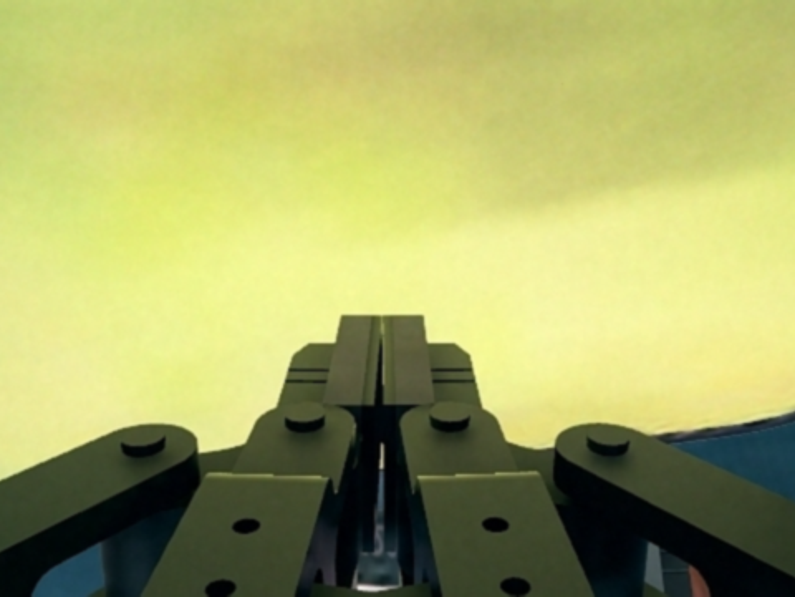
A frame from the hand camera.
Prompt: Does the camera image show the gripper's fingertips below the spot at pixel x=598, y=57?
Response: Yes.

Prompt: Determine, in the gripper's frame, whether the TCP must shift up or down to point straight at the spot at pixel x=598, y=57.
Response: Up.

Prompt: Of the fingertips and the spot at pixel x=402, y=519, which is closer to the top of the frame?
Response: The fingertips.

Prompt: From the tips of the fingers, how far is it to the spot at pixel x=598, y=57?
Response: 0.074 m.

